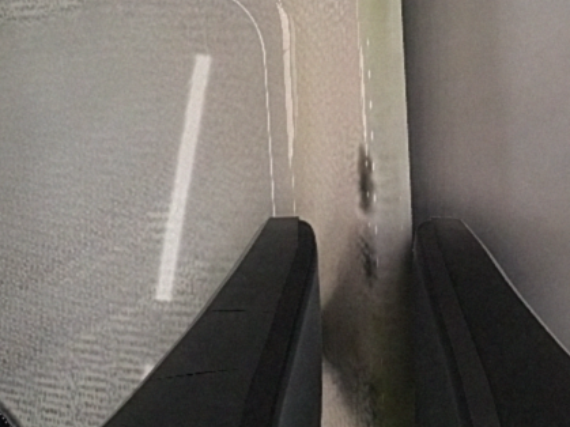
what is the distance from camera to the spot at (59, 346) minus the distance to the spot at (324, 146)
A) 27 millimetres B) 52 millimetres
Answer: A
what is the distance from camera to the spot at (19, 55) minus the distance to the spot at (329, 275)
A) 103 millimetres B) 26 millimetres C) 52 millimetres D) 202 millimetres
Answer: B
what is the distance from camera to the spot at (214, 259) minus the distance to the spot at (297, 390)
A) 41 millimetres B) 65 millimetres
Answer: A
From where this photo was taken, how far away is the spot at (180, 48)?
A) 586 millimetres B) 330 millimetres C) 105 millimetres D) 186 millimetres
Answer: C
I'm wondering how far the spot at (214, 259) is from the spot at (324, 146). (Unit: mm)
Answer: 25 millimetres.
